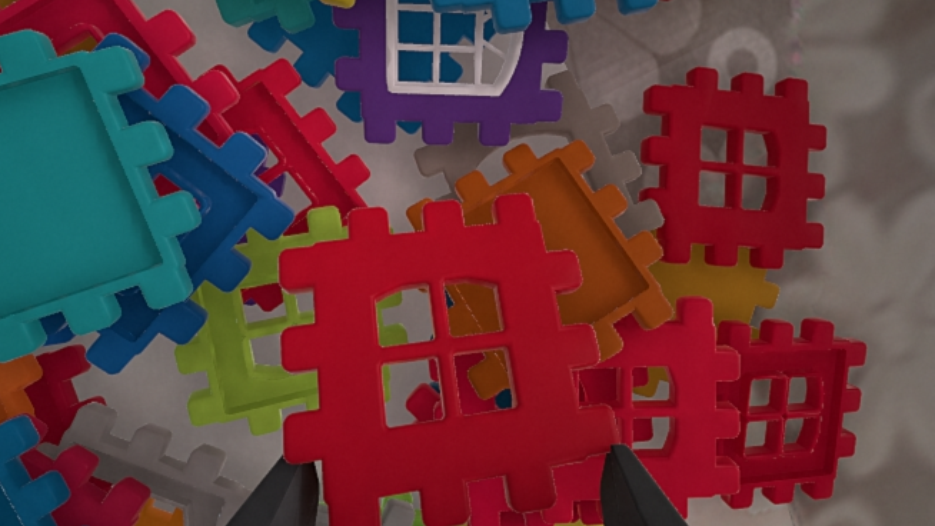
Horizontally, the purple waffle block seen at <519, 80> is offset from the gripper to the right.
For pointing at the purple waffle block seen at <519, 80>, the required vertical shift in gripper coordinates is up.
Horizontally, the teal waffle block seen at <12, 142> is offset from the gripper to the left.
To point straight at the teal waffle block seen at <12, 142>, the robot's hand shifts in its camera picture up.
